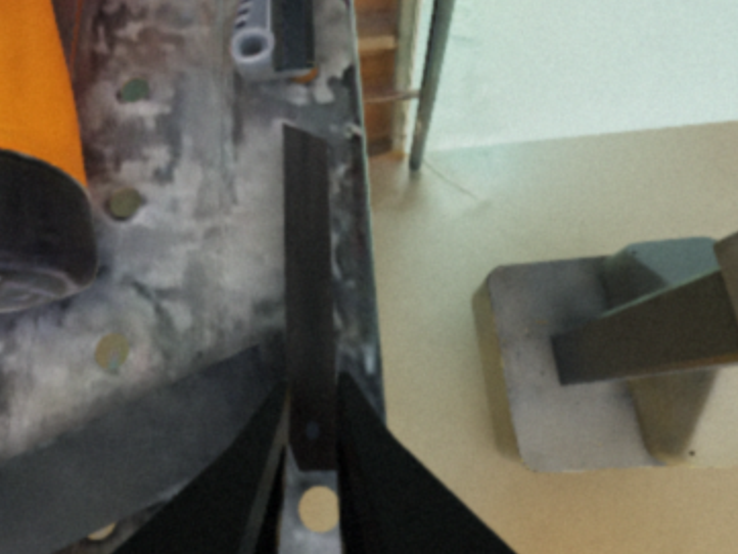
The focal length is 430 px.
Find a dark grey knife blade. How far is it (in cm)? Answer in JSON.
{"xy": [299, 240], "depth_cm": 12.7}
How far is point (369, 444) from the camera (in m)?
0.074
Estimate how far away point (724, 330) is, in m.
0.547
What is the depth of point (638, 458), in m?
0.969
